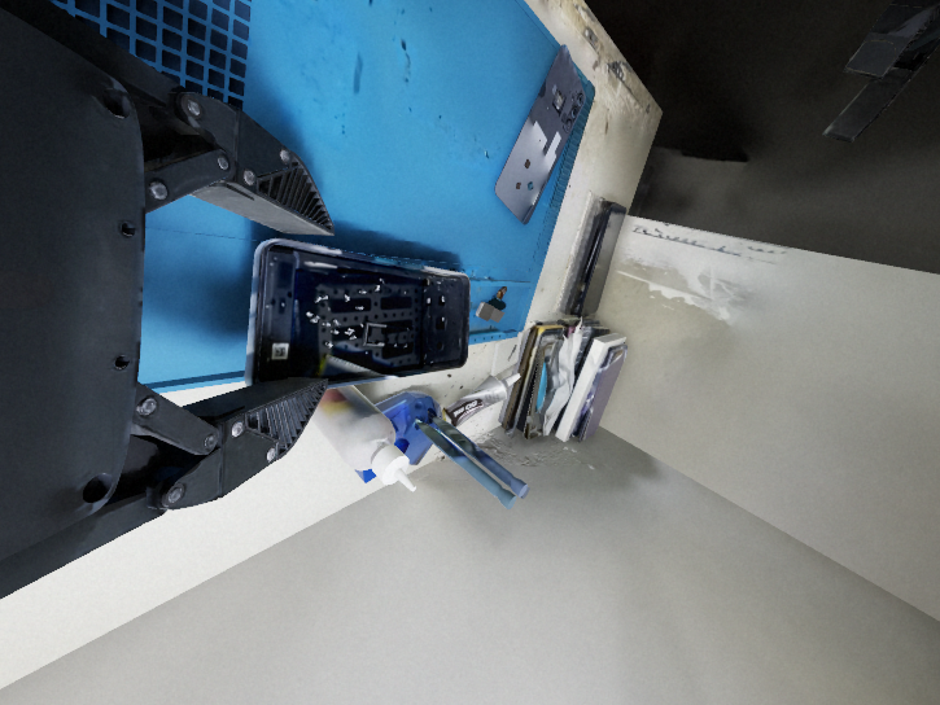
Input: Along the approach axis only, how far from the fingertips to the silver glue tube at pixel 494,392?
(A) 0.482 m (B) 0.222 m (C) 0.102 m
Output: (B)
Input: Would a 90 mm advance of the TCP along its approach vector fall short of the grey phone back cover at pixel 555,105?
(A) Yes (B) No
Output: (A)
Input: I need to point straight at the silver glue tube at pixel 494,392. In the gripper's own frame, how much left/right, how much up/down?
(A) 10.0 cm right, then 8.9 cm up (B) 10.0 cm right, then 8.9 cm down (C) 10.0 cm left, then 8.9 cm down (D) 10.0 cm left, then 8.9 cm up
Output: (B)
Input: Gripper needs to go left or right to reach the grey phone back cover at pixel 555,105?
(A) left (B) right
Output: (B)
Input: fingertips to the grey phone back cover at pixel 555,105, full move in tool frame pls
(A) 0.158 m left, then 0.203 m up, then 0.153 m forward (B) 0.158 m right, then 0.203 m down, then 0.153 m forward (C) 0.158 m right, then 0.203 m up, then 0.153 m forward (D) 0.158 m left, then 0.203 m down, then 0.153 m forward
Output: (C)
